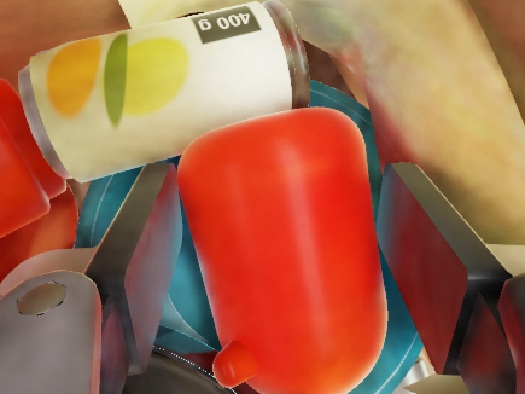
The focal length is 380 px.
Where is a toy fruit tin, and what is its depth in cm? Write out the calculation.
Pixel: (241, 48)
Edges: (29, 125), (304, 47)
Span in the image = √((304 − 29)² + (125 − 47)²) = 286 px
True span ≈ 5.6 cm
Depth = focal length × true span / span in the image = 380 × 5.6 / 286 = 7.4 cm
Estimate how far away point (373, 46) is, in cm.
9.2
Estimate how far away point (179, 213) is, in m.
0.09
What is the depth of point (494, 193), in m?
0.07
